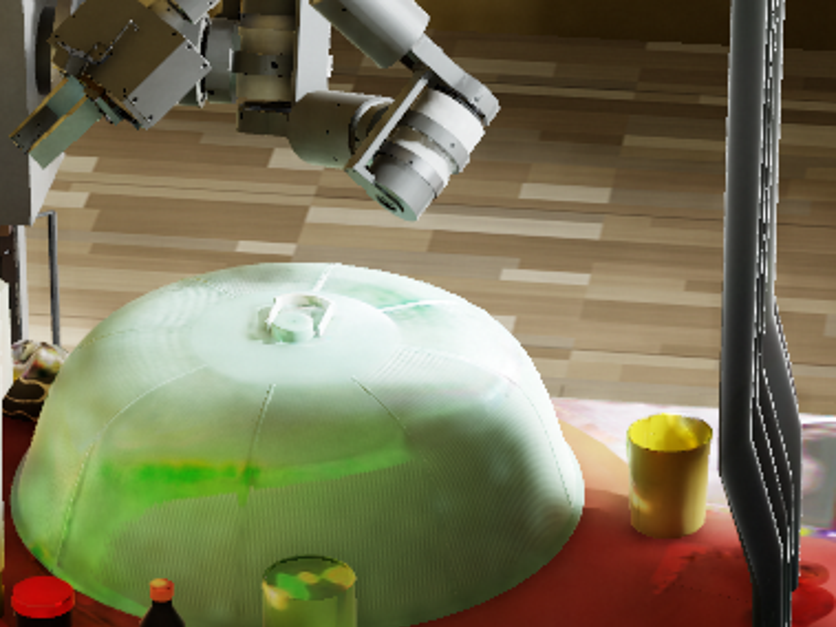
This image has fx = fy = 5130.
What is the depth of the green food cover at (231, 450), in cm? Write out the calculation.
Real size ~ 50.2 cm
Endpoints: (27, 450), (570, 450)
Size in the image = 570 - 27 = 543 px
Distance from the camera = focal length * real size / size in the image = 5130 * 50.2 / 543 = 474.3 cm
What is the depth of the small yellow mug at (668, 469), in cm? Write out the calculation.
Real size ~ 11.7 cm
Endpoints: (668, 413), (668, 538)
Size in the image = 538 - 413 = 125 px
Distance from the camera = focal length * real size / size in the image = 5130 * 11.7 / 125 = 480.2 cm
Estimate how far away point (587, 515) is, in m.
4.764
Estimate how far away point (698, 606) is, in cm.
461.6
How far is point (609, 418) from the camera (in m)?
4.927
